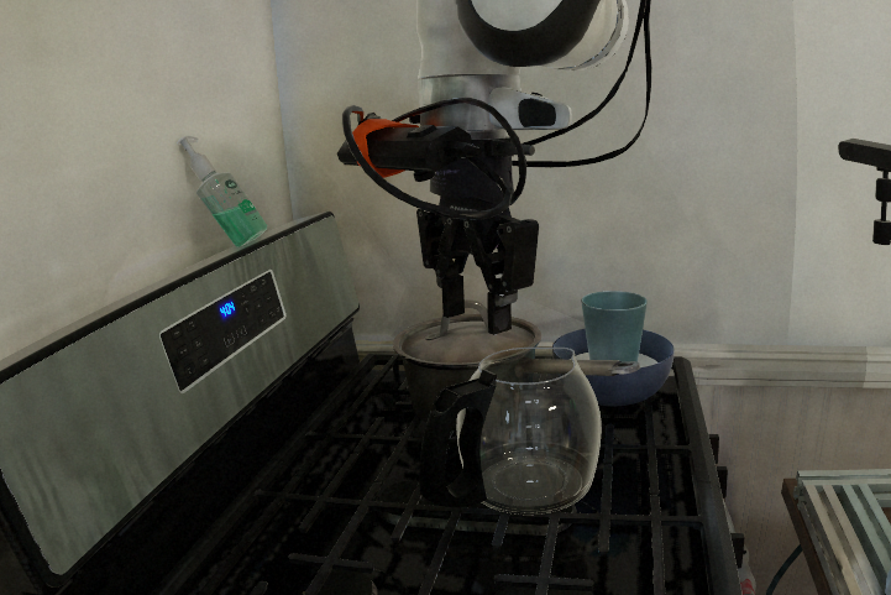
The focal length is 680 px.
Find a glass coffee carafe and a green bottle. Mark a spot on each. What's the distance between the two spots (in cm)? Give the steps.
Glass coffee carafe: at (523, 431), depth: about 63.3 cm
Green bottle: at (219, 197), depth: about 84.5 cm
Gap in the image plane: about 46.6 cm
Depth gap = 84.5 - 63.3 = 21.2 cm
Distance = sqrt(gap in the image plane^2 + depth gap^2) = sqrt(46.6^2 + 21.2^2) = 51.2 cm
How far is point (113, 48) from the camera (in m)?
0.706
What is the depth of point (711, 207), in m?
1.021
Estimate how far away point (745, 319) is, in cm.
107.1
